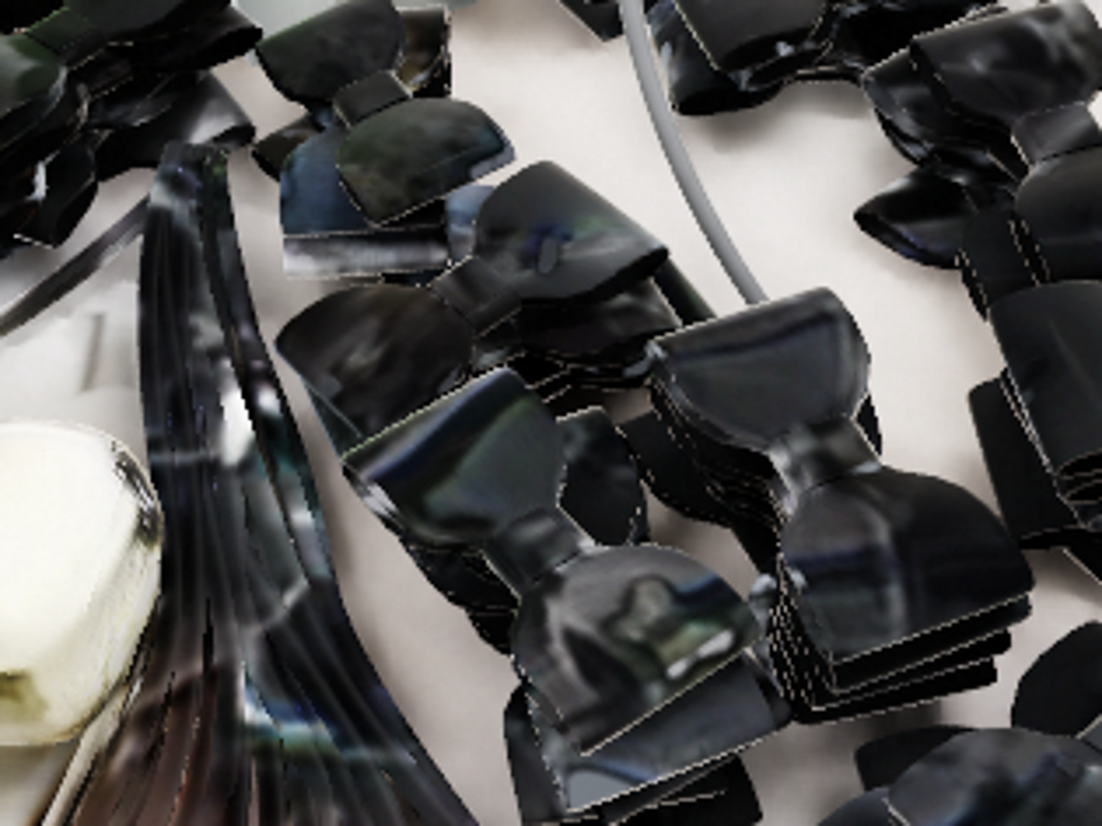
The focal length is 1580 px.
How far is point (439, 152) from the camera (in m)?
0.295
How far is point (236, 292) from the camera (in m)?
0.308
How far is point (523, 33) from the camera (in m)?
0.364
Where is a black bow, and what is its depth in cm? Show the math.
Location: (519, 260)
Edges: (308, 384), (615, 206)
Span in pixels = sqrt((615 - 308)^2 + (384 - 206)^2) = 355 px
True span: about 6.4 cm
Distance from the camera = focal length * true span / span in pixels = 1580 * 6.4 / 355 = 28.5 cm
